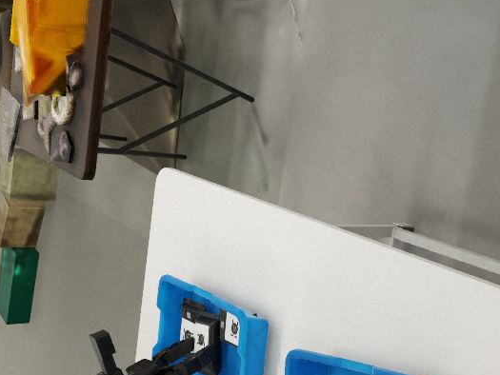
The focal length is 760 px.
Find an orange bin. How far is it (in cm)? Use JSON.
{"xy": [61, 30], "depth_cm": 209.4}
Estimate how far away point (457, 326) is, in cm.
104.8
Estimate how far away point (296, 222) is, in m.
1.338
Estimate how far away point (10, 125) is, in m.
2.637
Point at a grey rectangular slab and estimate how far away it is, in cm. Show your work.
Position in the image: (8, 111)
Endpoints: (3, 155), (12, 93)
Apparent size = sqrt((12 - 3)**2 + (155 - 93)**2) = 63 px
Real size ~ 22.4 cm
Depth = focal length * real size / apparent size = 760 * 22.4 / 63 = 270.2 cm
